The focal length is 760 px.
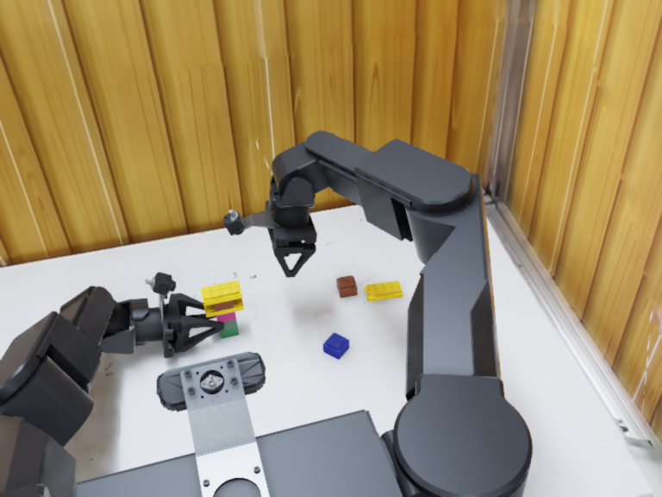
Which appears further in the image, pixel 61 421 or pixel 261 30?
pixel 261 30

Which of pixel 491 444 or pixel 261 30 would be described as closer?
pixel 491 444

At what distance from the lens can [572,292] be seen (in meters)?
1.384

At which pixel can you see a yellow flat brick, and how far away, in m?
(207, 294), 1.238 m

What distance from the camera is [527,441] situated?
0.650 metres

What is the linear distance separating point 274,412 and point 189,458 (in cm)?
54.1

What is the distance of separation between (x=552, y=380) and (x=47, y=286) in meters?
0.916

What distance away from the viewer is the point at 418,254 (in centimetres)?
98.4

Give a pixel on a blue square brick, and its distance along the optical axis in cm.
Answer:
[340,342], 125.2 cm

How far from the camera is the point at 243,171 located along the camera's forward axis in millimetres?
1451

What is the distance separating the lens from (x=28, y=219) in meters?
1.412

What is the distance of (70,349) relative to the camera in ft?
3.334

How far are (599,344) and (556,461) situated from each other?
28.8 centimetres

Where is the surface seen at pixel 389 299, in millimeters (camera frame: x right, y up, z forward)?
(104, -92, 1355)

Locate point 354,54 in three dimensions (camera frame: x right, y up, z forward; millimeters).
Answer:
(42, 344, 1346)

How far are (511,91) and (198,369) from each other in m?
0.998

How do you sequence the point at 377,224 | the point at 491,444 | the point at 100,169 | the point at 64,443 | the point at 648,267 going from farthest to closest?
the point at 100,169 → the point at 648,267 → the point at 377,224 → the point at 64,443 → the point at 491,444

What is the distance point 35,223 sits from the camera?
142.1 centimetres

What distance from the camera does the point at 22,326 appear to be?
4.393 feet
